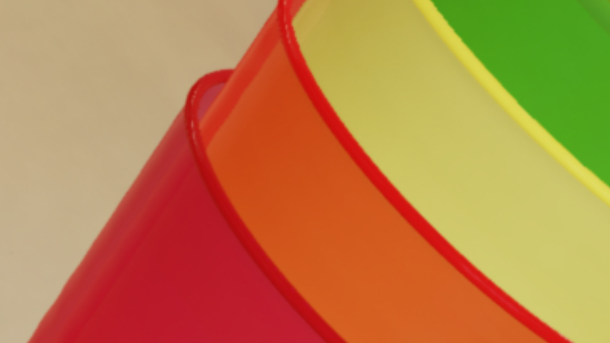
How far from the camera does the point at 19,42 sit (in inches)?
23.59

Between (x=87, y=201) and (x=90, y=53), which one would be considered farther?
(x=90, y=53)

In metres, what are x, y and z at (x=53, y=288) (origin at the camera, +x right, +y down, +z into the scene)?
(-0.042, 0.020, 0.527)

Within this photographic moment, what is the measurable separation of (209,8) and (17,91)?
0.384 feet

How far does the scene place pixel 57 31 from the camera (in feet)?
2.026

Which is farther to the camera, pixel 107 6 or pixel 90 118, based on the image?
pixel 107 6

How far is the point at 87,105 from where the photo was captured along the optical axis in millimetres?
599

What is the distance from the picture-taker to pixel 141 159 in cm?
59.7

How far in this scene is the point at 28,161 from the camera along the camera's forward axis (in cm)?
56.0

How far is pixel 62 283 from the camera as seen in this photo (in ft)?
1.742

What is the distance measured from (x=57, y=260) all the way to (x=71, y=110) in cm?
6.1

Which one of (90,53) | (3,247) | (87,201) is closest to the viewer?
(3,247)

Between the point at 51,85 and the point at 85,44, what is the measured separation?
0.030m

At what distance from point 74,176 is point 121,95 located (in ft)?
0.162

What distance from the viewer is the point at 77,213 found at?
1.828ft

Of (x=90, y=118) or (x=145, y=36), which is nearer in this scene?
(x=90, y=118)

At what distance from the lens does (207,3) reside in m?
0.693

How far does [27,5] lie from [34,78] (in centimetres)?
3.0

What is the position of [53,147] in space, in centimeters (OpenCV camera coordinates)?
(-4.6, -0.4, 57.2)

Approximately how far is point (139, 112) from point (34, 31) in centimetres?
2.6

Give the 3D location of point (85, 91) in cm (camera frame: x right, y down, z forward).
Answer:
(-4.2, -1.5, 60.4)

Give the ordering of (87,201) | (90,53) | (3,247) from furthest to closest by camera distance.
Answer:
1. (90,53)
2. (87,201)
3. (3,247)

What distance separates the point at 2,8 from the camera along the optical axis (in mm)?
606
